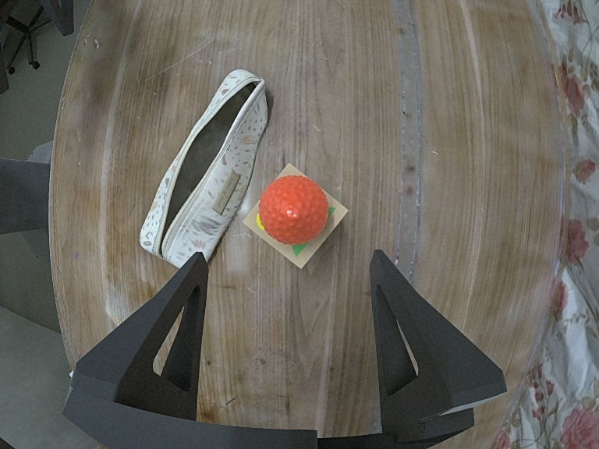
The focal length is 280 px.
- Q: lateral offset of the pen bag at (232, 150) from the end effector's fingertips.
- 5.5 cm to the left
- how much distance between gripper fingers and the orange-red dimpled toy at (289, 216)
- 2.0 cm
- In the approach direction, what's the distance between the fingertips and the pen bag at (232, 150)?
- 14.3 cm
- In this picture, the spot at (416, 47) is left of the gripper or right?
- right
- Estimate the distance between the fingertips and the spot at (51, 238).
- 37.8 cm
- Looking at the image, how far left or right of the fingertips is the spot at (586, 92)?
- 38.9 cm to the right
- How deep is the spot at (586, 92) relative to the fingertips, in the gripper's pointing direction?
- 19.3 cm
